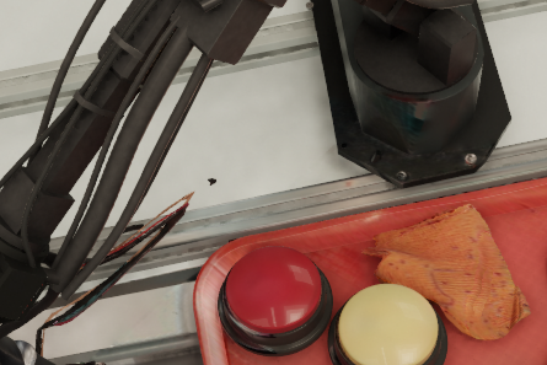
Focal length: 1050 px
The true width of the red button @ (280, 321) is 3 inches.
The distance from the camera to the orange cloth is 31 inches.
The photo places the red button @ (280, 321) at a depth of 30 inches.
From where the picture was taken, the yellow button @ (395, 331) is about 29 inches away.
